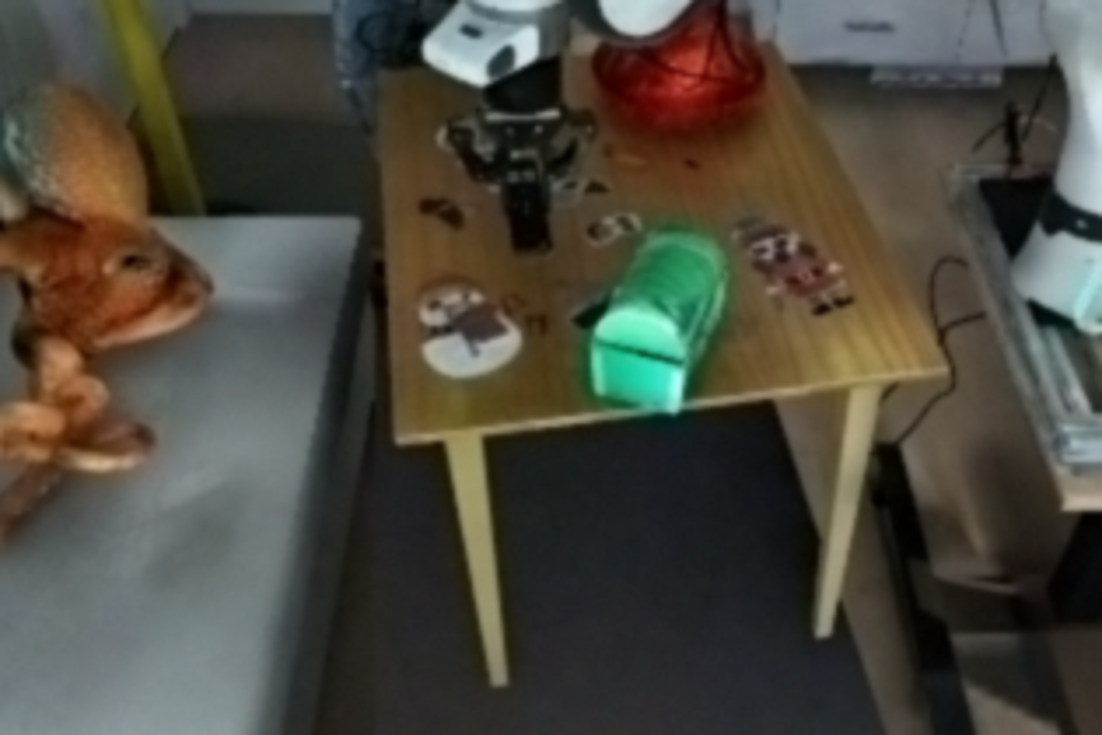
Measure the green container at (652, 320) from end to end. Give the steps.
Physical size ≈ 16.0 cm
Opposite edges: (624, 398), (696, 231)
Size in the image = √((696 − 624)² + (398 − 231)²) = 182 px
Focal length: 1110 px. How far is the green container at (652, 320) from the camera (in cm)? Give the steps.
Depth = focal length × physical size / size in the image = 1110 × 16.0 / 182 = 97.6 cm
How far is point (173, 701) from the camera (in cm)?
131.7
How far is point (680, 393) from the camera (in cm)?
94.6
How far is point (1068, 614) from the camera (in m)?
1.811
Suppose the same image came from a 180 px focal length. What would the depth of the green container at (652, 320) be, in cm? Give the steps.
Depth = focal length × physical size / size in the image = 180 × 16.0 / 182 = 15.8 cm
